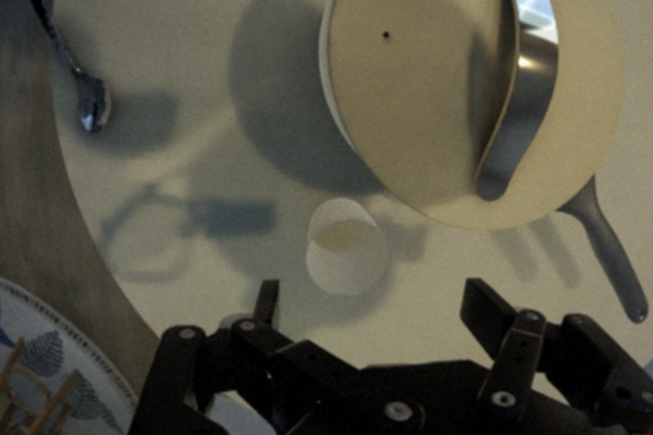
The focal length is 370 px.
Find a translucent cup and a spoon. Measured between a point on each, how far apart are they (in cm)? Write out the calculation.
Translucent cup: pixel (355, 261), depth ≈ 33.6 cm
Spoon: pixel (100, 104), depth ≈ 27.2 cm
Difference across the image ≈ 26.5 cm
Depth difference = 33.6 − 27.2 = 6.4 cm
Total distance = √(difference across the image² + depth difference²) = √(26.5² + 6.4²) = 27.3 cm
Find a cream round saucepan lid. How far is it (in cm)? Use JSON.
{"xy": [464, 103], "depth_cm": 17.7}
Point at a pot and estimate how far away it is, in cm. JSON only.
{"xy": [594, 215], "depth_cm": 22.3}
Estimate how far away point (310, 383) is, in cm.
8.2
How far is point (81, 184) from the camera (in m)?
0.307
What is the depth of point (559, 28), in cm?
15.7
